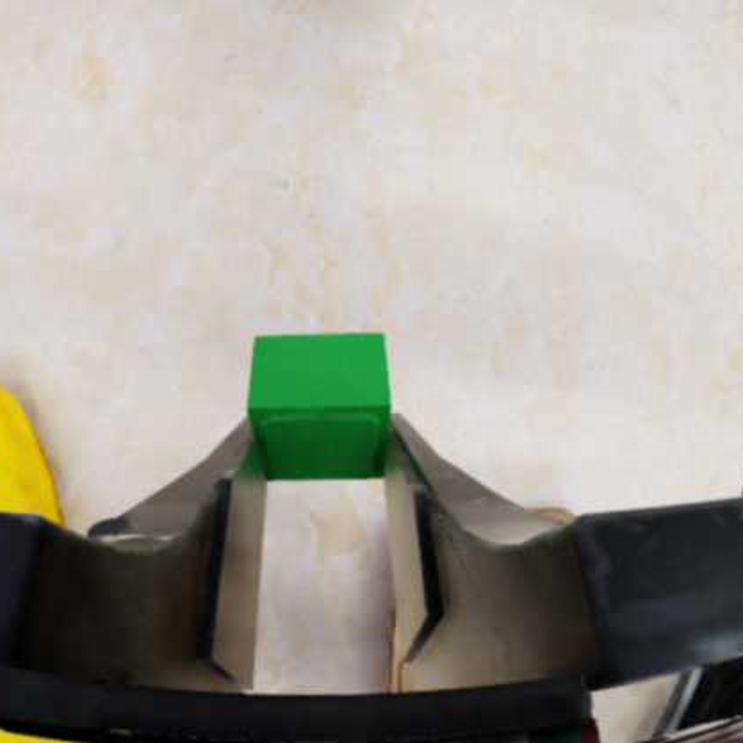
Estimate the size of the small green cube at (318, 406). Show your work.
Real span ≈ 3.7 cm
Opposite edges: (318, 334), (318, 480)
Span in the image = 480 − 334 = 146 px
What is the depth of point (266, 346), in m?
0.133
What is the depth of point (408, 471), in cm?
10.7
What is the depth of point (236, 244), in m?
0.291
